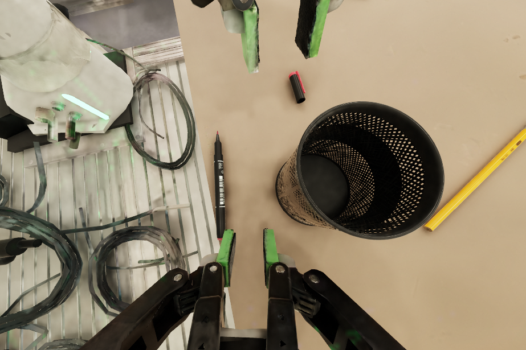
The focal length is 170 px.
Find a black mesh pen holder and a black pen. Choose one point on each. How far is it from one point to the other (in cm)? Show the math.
Black mesh pen holder: pixel (310, 184), depth ≈ 19.4 cm
Black pen: pixel (220, 201), depth ≈ 18.5 cm
Gap in the image plane ≈ 10.1 cm
Depth gap = 19.4 - 18.5 = 0.9 cm
Straight-line distance = √(gap in the image plane² + depth gap²) = √(10.1² + 0.9²) = 10.1 cm
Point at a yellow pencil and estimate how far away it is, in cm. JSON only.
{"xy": [434, 221], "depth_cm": 17.8}
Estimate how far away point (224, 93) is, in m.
0.222
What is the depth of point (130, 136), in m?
0.355
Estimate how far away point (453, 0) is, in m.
0.237
